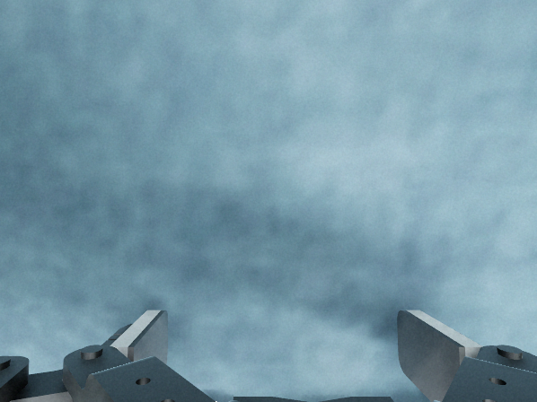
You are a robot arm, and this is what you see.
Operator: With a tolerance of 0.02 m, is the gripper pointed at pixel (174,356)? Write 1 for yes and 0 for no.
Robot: 0
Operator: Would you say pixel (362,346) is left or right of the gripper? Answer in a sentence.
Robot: In the photo, pixel (362,346) is found to the right of the gripper.
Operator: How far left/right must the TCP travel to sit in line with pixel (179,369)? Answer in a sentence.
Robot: The horizontal offset in the image from the tool tip to pixel (179,369) is 0.042 m to the left.
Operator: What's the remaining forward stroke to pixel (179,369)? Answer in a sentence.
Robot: The along-axis distance from the fingertips to pixel (179,369) works out to 0.011 m.
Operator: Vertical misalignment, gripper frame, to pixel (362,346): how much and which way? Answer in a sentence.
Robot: The tool-frame vertical offset from the gripper line to pixel (362,346) comes out to 0.008 m down.
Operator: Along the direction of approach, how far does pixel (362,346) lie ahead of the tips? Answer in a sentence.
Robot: Moving straight along its axis, the tool tip reaches the level of pixel (362,346) after 0.005 m.
